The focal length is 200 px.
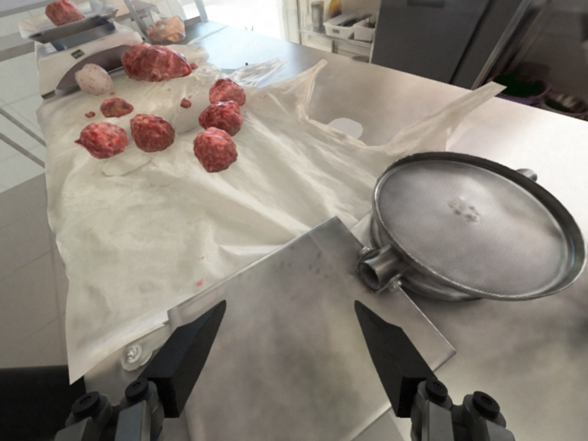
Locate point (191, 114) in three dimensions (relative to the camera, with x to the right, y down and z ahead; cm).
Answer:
(-24.0, -24.7, 46.4)

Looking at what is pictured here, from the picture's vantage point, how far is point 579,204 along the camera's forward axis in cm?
24.2

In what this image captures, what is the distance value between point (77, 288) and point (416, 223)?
15.80 inches

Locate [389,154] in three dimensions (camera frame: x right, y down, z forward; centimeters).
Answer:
(15.1, -10.5, 31.6)

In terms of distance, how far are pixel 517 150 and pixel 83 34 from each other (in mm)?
1098

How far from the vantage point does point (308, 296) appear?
0.188 m

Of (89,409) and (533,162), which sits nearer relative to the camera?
(89,409)

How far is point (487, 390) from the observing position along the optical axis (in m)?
0.164

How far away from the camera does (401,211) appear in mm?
189

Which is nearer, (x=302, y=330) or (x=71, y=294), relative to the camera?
(x=302, y=330)

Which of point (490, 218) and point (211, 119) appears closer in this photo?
point (490, 218)

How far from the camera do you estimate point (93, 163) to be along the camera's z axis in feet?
1.292

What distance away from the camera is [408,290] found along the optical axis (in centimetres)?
21.1

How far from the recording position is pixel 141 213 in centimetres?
30.8

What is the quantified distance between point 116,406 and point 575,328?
13.16 inches

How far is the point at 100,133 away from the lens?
377 millimetres

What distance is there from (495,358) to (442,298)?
0.199 ft
